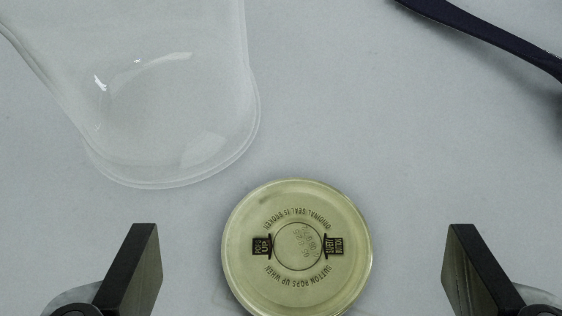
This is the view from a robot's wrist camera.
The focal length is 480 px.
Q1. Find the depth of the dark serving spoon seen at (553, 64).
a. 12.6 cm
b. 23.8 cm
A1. b. 23.8 cm

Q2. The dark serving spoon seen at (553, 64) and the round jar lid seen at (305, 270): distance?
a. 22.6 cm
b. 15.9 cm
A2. b. 15.9 cm

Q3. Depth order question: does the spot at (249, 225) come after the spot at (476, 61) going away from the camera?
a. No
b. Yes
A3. a. No

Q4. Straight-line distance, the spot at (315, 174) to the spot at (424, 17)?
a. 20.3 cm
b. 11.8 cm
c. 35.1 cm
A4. b. 11.8 cm

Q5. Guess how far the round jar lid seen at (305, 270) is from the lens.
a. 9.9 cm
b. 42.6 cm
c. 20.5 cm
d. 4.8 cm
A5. c. 20.5 cm

